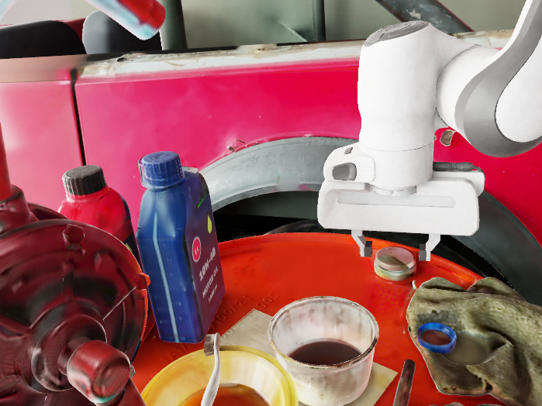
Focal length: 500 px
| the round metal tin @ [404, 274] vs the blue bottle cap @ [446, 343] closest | The blue bottle cap |
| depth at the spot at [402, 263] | 0.680 meters |
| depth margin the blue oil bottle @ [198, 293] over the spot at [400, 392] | 0.119 meters |
